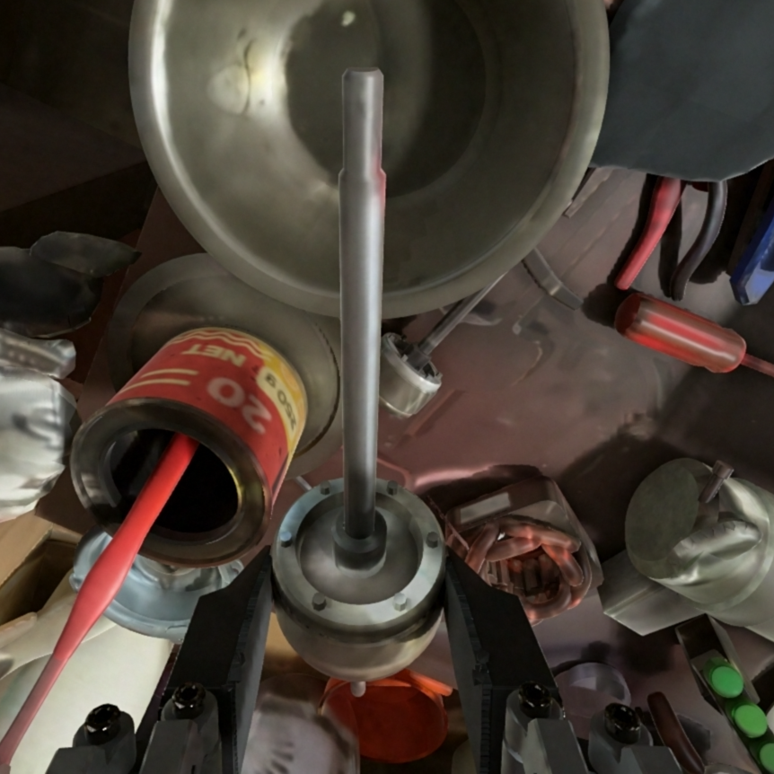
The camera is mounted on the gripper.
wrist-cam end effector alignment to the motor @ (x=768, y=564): Right 20.5cm / down 7.6cm.
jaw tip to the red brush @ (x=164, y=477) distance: 12.7cm.
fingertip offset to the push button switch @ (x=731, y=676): Right 21.5cm / down 16.5cm / forward 14.6cm.
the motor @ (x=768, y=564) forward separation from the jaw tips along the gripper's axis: 11.4cm.
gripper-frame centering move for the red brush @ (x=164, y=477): Left 8.5cm / down 2.0cm.
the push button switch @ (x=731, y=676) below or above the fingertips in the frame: Below.
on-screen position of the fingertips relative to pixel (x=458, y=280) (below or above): Below.
